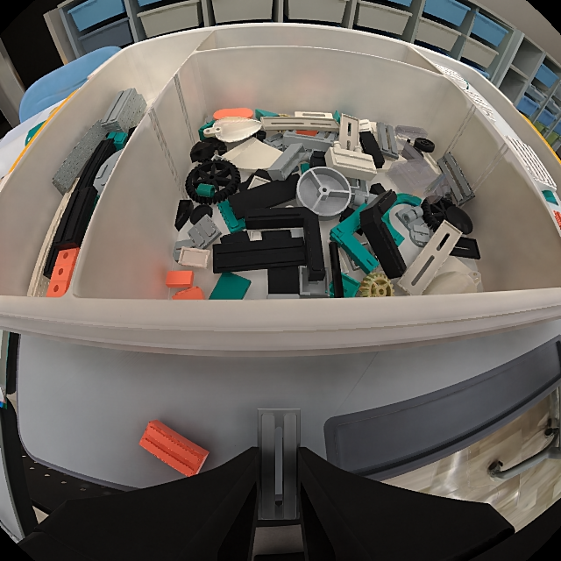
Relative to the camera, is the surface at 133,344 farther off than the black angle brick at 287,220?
No.
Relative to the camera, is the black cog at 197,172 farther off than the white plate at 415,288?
Yes.
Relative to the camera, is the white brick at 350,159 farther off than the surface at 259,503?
Yes.
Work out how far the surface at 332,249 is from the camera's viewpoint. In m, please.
0.136
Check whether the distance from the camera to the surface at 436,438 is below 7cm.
No.
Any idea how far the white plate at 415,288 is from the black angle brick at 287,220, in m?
0.083
